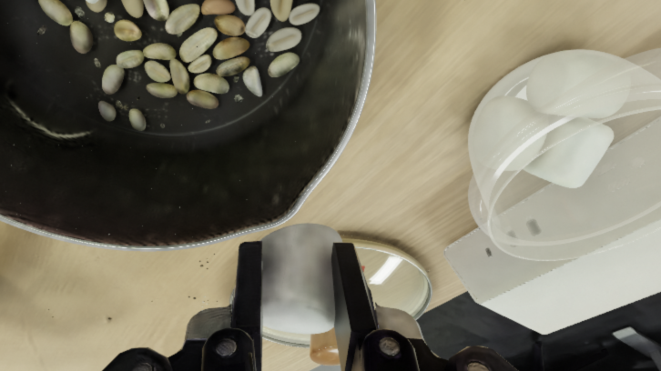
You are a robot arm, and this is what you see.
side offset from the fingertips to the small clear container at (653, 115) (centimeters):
16.2 to the right
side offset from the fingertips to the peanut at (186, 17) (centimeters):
4.5 to the left
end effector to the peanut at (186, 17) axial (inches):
3.5
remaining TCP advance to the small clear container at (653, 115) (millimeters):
73
